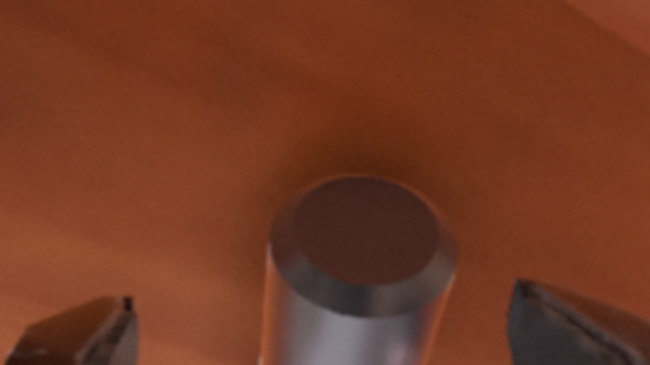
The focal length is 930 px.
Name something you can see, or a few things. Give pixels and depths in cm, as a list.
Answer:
- dark grey lipstick (337, 330): 9.9 cm

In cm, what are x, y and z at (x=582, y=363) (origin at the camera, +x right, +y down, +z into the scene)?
(2.2, 1.6, 8.2)

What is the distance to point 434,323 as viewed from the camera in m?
0.105

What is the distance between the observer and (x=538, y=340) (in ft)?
0.306

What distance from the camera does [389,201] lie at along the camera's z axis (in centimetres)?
10.5

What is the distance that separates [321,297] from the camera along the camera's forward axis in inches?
3.83

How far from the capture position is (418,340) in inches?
4.09

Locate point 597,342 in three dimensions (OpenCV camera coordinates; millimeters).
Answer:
(23, 14, 82)

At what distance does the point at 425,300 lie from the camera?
0.099m

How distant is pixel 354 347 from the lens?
3.96 inches

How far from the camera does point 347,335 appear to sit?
9.9 cm
